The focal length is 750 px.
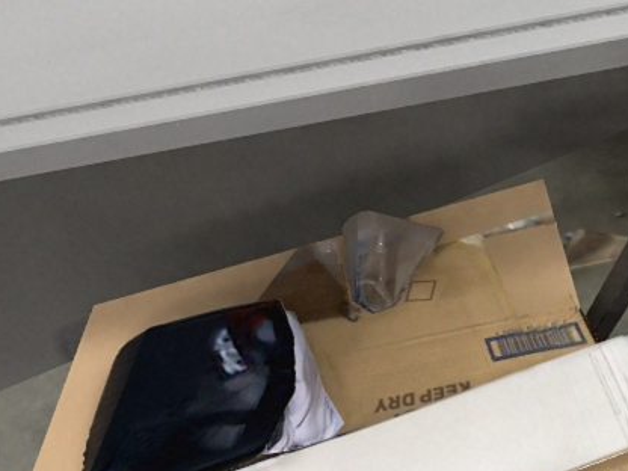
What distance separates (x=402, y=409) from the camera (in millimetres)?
934

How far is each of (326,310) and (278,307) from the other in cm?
14.3

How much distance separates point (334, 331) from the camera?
99.9 centimetres

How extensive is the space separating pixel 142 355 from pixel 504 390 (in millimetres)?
433

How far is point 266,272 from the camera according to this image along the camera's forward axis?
41.54 inches

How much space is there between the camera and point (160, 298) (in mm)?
1033

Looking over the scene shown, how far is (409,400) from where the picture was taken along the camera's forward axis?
3.087 ft

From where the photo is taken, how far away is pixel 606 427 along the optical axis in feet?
2.887

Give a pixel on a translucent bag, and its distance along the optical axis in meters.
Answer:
(372,275), 1.012 meters

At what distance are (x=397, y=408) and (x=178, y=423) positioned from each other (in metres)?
0.271

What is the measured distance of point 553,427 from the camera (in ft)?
2.890

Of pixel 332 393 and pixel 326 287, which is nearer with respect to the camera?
pixel 332 393

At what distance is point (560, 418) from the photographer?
88.6 cm

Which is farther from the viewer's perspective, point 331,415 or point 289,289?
point 289,289

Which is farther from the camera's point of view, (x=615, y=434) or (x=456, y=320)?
(x=456, y=320)

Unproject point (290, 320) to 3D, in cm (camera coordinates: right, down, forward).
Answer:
(-3.0, 10.7, 94.0)

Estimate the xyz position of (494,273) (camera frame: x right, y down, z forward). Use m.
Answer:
(0.244, 0.053, 1.049)

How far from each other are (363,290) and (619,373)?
1.054ft
